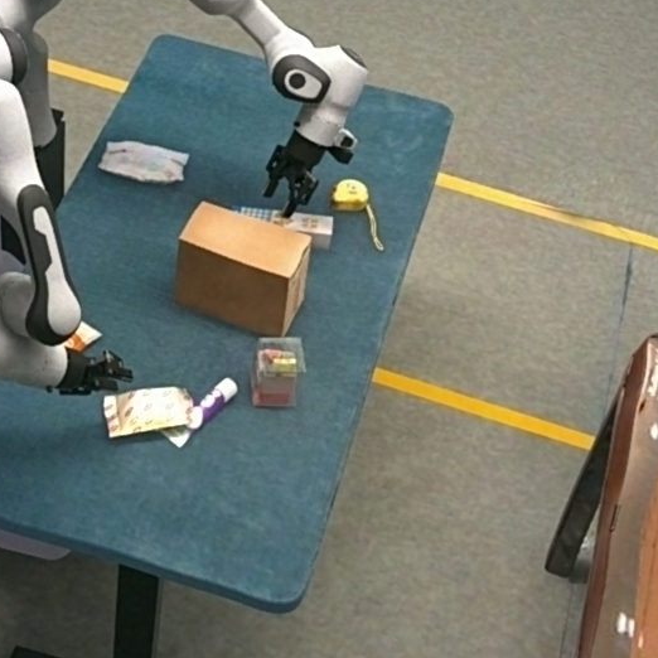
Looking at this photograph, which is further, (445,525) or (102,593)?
(445,525)

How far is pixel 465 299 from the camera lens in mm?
4287

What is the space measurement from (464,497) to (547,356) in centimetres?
55.2

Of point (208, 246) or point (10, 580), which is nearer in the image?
point (208, 246)

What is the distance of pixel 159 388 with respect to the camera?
2.886m

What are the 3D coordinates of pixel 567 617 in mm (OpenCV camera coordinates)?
(546, 658, 3619)

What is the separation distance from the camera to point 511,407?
4039 millimetres

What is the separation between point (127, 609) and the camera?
303.6 centimetres

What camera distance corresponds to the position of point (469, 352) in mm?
4153

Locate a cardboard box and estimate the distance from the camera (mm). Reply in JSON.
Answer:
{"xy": [228, 282], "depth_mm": 3006}

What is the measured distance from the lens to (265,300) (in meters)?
3.002

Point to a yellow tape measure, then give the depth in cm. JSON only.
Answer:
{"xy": [347, 194], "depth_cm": 331.9}

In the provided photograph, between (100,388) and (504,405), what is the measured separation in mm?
1523

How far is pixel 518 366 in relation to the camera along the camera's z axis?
4142 mm

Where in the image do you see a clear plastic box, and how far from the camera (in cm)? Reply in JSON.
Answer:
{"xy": [274, 381], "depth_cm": 288.8}

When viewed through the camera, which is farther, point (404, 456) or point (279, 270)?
point (404, 456)

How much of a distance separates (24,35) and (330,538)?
53.03 inches

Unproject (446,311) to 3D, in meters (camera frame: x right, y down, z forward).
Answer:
(0.314, -0.045, 4.245)

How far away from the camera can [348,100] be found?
3.022m

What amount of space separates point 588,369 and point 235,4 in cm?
165.3
